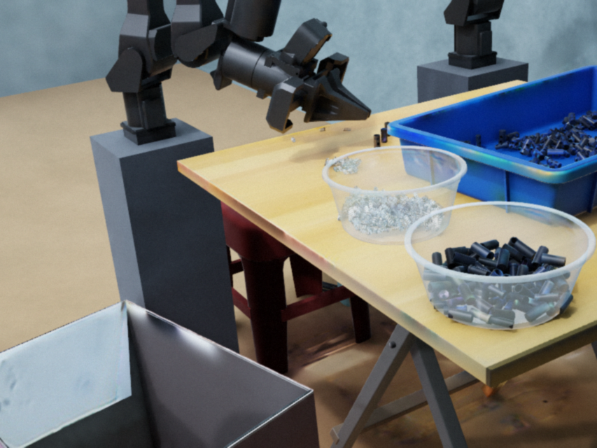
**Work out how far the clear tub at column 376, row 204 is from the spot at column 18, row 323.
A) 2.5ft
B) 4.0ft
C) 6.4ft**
B

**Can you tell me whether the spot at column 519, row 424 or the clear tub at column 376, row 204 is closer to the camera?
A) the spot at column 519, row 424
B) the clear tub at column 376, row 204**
B

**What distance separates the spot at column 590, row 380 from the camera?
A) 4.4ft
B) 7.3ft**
A

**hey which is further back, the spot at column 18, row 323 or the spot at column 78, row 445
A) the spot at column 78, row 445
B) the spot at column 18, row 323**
B

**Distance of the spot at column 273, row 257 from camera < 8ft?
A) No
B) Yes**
B

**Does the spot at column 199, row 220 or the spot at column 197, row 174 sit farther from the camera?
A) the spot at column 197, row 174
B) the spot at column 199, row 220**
B

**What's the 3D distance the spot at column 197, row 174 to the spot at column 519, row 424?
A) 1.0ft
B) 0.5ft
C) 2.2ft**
C

